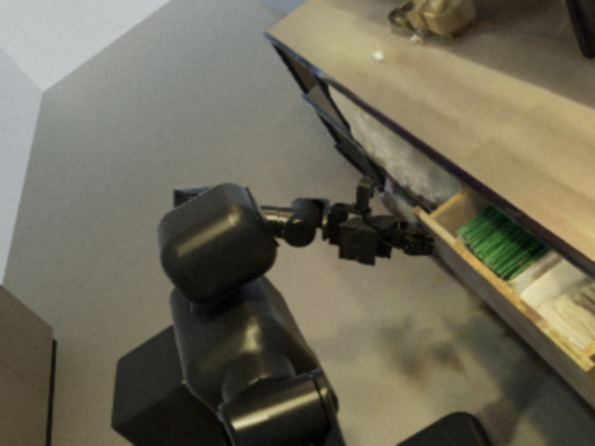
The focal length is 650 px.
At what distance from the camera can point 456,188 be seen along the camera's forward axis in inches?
74.05

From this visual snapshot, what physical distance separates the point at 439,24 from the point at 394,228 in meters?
0.738

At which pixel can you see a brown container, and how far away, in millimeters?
(447, 22), 1838 millimeters

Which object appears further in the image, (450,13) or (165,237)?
(450,13)

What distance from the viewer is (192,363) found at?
0.900m

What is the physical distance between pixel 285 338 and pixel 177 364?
0.196 meters

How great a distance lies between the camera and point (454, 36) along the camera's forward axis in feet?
6.220

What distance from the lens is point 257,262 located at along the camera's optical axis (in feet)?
2.926

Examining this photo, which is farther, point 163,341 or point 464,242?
point 464,242

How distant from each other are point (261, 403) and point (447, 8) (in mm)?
1543

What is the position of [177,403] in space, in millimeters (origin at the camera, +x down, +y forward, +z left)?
(270, 977, 179)

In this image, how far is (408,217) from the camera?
2535mm

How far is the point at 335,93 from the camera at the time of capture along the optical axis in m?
2.341

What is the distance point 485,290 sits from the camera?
4.310 feet

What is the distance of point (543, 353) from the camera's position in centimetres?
120.8

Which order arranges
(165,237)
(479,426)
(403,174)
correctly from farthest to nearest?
(403,174)
(479,426)
(165,237)

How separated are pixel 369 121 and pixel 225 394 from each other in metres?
1.351

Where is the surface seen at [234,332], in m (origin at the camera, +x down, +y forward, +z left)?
(0.150, 0.895, 0.086)
